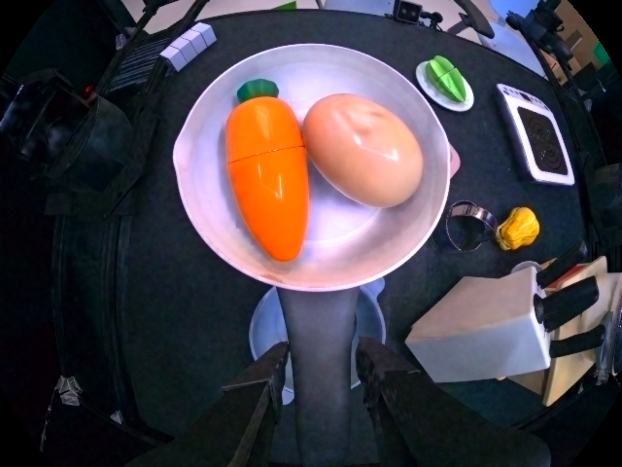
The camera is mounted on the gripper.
Q1. camera to the knife block located at x=504, y=328 distance pls
(in inches)
A1. Approx. 5.0 inches.

Q2. is the camera less than 1 inch away from the round food located at x=383, y=174
A2. No.

Q3. Given the green vegetable located at x=449, y=85 and the carrot located at x=254, y=146, return the one closer to the camera.
A3. The carrot.

Q4. Find how much deeper the spot at pixel x=190, y=242 is than the spot at pixel x=407, y=371 in this image. (in inches)
A4. Approx. 7.7 inches.

Q5. Does the camera see the spot at pixel x=272, y=269 from a shorter distance than the white dish located at x=419, y=71?
A5. Yes.

